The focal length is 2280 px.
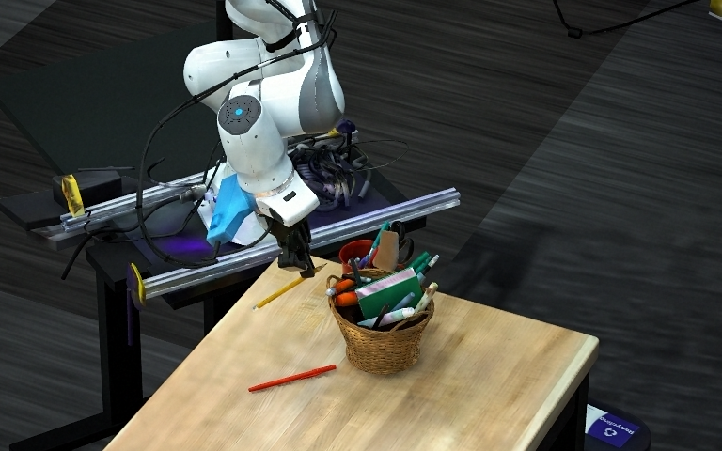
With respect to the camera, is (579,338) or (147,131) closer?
(579,338)

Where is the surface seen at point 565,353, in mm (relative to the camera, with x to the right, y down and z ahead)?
(339, 213, 3785)

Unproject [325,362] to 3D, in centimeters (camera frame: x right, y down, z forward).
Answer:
(-5.8, 22.6, 376.5)

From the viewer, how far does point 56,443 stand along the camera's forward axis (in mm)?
5094

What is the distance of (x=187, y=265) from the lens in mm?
3450

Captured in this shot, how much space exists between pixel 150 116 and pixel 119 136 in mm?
95

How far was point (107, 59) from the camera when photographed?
4743mm

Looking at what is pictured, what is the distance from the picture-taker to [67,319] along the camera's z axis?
5.51 metres

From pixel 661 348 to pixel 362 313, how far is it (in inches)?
73.26

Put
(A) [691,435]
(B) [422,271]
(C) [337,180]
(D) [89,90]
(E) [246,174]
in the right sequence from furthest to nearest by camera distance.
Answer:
1. (A) [691,435]
2. (D) [89,90]
3. (C) [337,180]
4. (B) [422,271]
5. (E) [246,174]

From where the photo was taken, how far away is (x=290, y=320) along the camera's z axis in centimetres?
385.9

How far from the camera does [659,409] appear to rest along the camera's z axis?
5238 millimetres

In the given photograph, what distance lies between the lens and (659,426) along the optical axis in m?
5.19

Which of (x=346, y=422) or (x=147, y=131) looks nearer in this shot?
(x=346, y=422)

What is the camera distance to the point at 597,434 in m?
4.32

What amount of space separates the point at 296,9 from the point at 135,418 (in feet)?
2.30

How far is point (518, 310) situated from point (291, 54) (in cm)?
218.1
